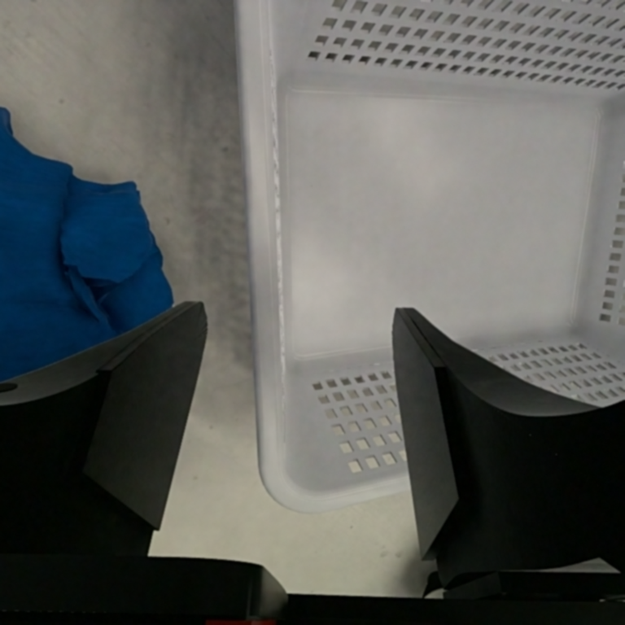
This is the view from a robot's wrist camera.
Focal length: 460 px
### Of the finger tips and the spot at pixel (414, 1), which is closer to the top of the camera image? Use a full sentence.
The spot at pixel (414, 1) is nearer the top of the camera image than the finger tips.

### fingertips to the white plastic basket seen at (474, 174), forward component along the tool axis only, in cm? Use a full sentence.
For the fingertips to be even with the white plastic basket seen at (474, 174), the arm must advance 19.3 cm.

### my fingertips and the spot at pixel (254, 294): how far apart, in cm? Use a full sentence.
The distance separating the spot at pixel (254, 294) from the fingertips is 5.6 cm.

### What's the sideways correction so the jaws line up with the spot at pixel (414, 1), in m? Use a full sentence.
Lining my fingers up with the spot at pixel (414, 1) takes a sideways move of 0.051 m right.

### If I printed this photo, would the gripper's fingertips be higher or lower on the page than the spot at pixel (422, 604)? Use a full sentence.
In the photo, the gripper's fingertips appear higher than the spot at pixel (422, 604).

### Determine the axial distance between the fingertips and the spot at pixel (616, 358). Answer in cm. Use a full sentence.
The fingertips would come level with the spot at pixel (616, 358) after a forward move of 10.0 cm.

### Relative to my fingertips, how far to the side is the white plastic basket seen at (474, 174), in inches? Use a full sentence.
The lateral offset of the white plastic basket seen at (474, 174) from the gripper fingertips is 4.8 in right.

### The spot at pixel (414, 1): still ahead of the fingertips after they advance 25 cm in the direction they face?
no

